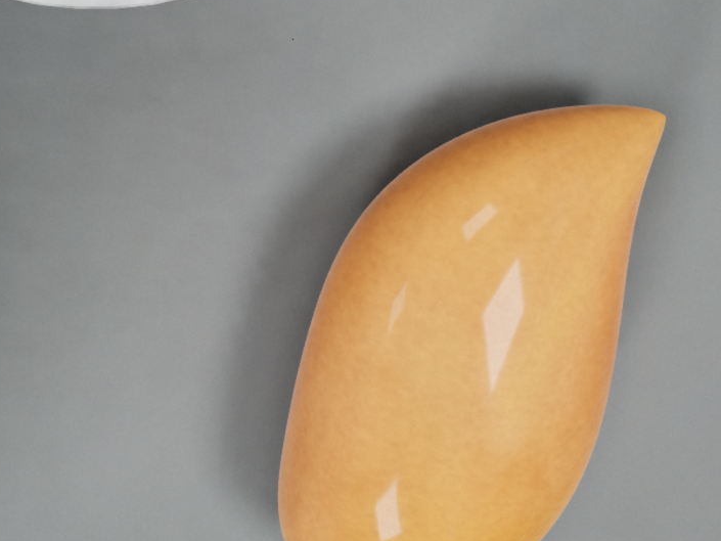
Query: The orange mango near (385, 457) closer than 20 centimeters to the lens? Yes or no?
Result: No
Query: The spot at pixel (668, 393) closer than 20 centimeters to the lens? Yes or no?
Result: No
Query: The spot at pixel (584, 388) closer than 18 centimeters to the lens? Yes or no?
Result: No
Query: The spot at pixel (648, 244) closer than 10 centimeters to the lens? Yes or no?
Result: No
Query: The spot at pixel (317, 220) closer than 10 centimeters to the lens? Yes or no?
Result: No
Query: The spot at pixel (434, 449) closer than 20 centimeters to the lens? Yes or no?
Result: No
